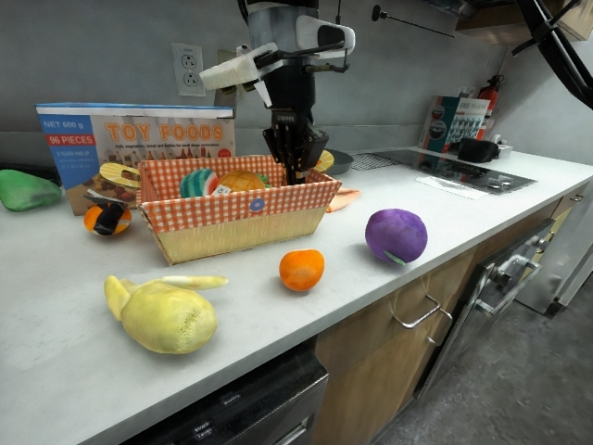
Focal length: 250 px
Prompt: From where this photo was taken, how far away is the banana plush toy at pixel <157, 303> (inches)?
Response: 8

Prompt: depth from camera for the purple toy at pixel <400, 232>
(in inches)
Response: 13

Prompt: How far is the green toy at pixel <17, 193> located from the orange toy at pixel <119, 217> (inches)?
Response: 8

Prompt: Quick one: depth of the green toy at pixel <17, 193> (inches)?
Response: 16

Prompt: what is distance of the oven door at pixel <474, 318> to the camera
(in inches)
Response: 32

Prompt: By what amount is the surface at <561, 25> deeper than the orange toy at pixel <119, 217> (inches)?
Response: 23

Prompt: Give me the range from the camera to the freezer door at pixel <577, 279>. (in inches)
Response: 54

